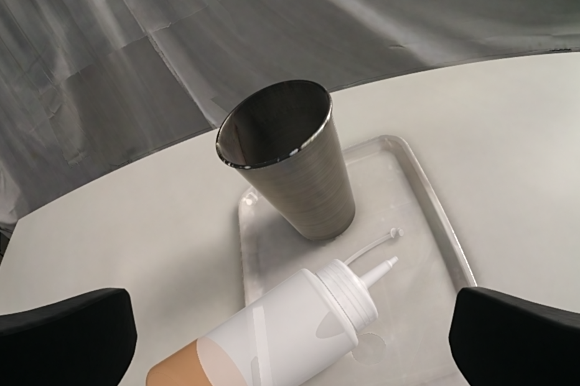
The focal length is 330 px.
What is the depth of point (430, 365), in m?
0.206
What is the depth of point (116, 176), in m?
0.541
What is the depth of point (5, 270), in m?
0.620
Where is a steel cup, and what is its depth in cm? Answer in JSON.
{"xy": [290, 173], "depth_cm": 20.3}
